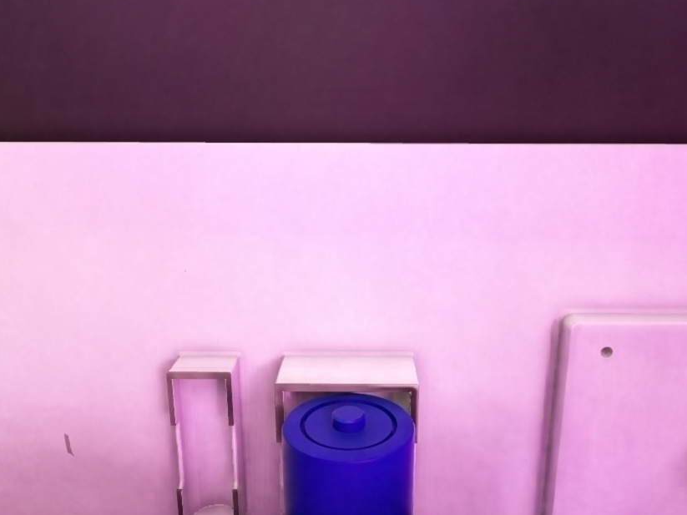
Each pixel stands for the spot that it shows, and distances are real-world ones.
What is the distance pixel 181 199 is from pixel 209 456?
0.08 meters

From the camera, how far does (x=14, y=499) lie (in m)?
0.19

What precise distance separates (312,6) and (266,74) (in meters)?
0.02

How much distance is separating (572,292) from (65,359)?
0.499 feet

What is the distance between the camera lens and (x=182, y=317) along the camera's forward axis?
0.17 m

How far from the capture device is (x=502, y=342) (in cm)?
17.3

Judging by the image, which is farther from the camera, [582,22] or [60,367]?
[60,367]

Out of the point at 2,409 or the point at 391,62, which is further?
the point at 2,409

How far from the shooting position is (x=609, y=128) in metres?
0.17

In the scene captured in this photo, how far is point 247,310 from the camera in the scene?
0.568ft

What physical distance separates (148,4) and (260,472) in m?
0.14

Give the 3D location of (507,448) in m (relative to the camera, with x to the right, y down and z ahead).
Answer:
(0.052, 0.060, 0.182)

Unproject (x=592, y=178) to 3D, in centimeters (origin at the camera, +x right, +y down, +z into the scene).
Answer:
(6.9, -2.2, 16.1)

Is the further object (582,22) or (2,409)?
(2,409)

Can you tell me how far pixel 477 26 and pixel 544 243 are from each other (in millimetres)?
63

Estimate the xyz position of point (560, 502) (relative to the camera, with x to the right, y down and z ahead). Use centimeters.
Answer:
(6.6, 7.5, 17.6)

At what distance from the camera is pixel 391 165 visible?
162mm

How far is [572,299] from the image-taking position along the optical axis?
0.17 m

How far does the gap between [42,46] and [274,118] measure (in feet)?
0.22

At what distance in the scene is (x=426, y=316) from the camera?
17.2cm

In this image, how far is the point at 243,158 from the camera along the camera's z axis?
163 mm
